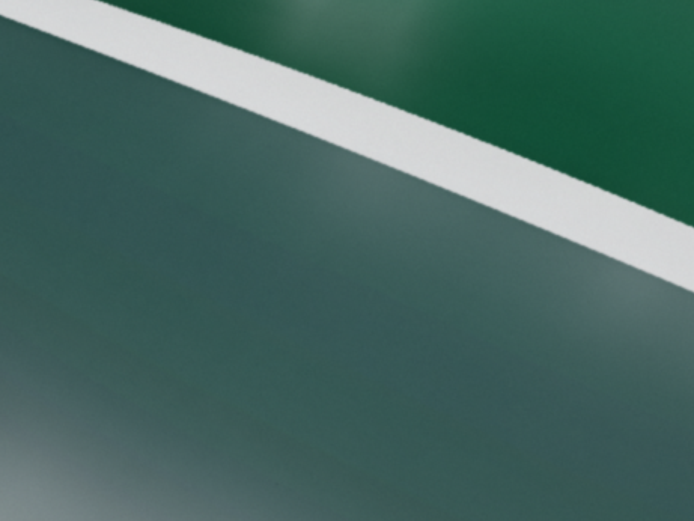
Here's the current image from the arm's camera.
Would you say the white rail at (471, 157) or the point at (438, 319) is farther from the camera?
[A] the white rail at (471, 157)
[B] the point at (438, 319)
A
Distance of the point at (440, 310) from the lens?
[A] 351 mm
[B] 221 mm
A
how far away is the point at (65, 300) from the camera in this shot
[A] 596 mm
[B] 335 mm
B
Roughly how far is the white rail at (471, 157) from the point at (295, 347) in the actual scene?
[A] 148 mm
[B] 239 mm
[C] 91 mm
A
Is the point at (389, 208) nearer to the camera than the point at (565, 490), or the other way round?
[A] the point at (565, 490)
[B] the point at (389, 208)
A
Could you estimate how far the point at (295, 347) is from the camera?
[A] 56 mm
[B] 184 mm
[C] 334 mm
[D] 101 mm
C
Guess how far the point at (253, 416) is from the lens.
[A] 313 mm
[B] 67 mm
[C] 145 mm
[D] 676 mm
A
